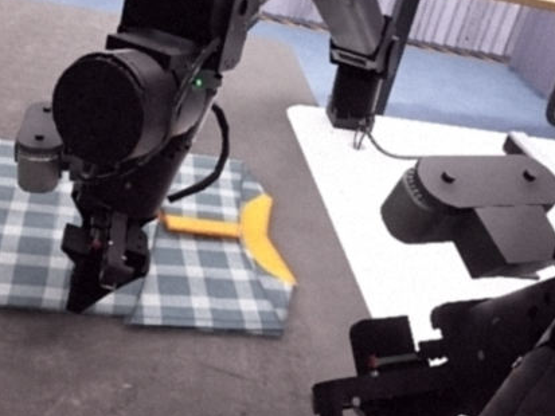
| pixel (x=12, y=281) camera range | 23.1 inches. |
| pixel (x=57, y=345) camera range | 21.6 inches. |
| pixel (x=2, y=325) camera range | 21.7 inches. |
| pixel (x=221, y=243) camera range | 27.1 inches. |
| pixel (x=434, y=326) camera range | 13.1 inches. |
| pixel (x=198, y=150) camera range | 33.6 inches. |
